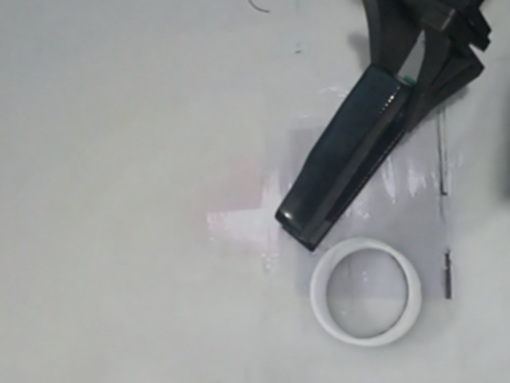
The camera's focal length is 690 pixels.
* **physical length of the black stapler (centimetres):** 15.7
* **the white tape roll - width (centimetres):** 10.0
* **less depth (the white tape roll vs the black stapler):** black stapler
